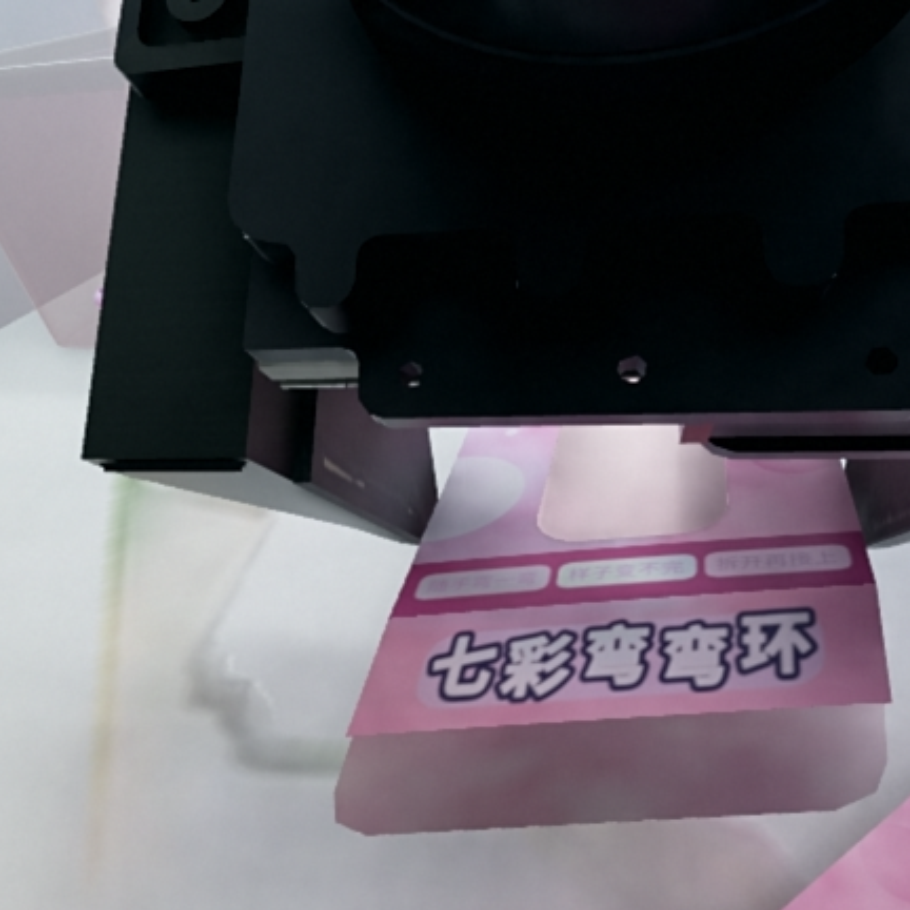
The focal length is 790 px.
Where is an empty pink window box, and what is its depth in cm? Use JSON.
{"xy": [715, 685], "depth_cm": 11.1}
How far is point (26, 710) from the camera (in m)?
0.234
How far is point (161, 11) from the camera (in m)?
0.105
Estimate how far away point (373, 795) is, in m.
0.109
